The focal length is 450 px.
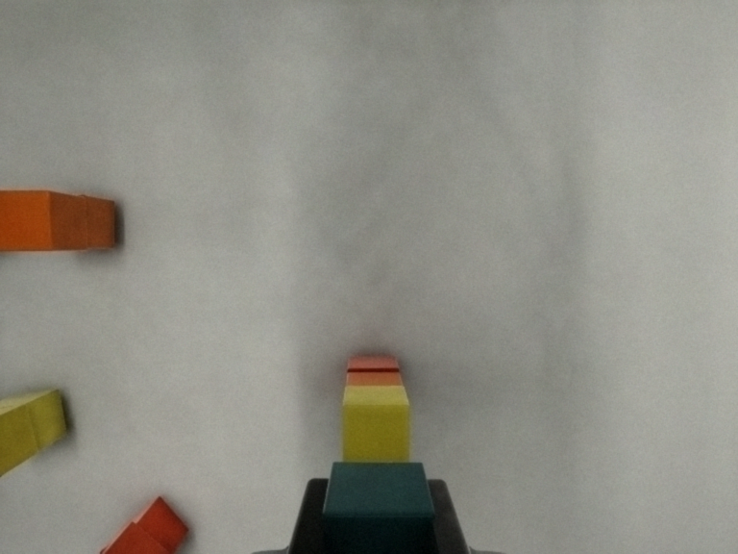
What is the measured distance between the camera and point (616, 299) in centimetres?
24.9

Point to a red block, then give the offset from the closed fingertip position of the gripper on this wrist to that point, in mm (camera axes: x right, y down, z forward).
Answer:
(159, 527), offset (-111, 67, 114)

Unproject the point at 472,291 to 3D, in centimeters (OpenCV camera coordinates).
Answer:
(5.6, 0.8, 24.8)

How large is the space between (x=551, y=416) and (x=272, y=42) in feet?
0.828

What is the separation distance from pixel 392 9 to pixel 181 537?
303mm

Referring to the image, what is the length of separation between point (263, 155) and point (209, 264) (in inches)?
2.58

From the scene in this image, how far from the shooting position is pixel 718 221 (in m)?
0.247

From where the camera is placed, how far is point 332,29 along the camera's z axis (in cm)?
23.8

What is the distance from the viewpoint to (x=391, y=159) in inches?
9.56

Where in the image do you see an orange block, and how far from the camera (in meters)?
(94, 214), 0.224 meters

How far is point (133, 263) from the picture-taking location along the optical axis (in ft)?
0.803

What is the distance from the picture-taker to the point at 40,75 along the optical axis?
0.782 ft

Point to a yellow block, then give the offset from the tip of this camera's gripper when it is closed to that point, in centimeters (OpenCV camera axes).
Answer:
(44, 402), offset (-17.1, 0.2, 11.3)

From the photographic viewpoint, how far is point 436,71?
0.240 m

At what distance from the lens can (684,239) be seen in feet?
0.810

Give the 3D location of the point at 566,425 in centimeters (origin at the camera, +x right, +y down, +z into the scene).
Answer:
(11.0, 8.3, 25.3)

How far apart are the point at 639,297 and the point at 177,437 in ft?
0.873

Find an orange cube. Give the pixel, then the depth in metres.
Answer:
[19,221], 0.192 metres

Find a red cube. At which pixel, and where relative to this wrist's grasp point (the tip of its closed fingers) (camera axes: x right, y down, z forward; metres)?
[376, 365], offset (0.001, -0.019, 0.105)
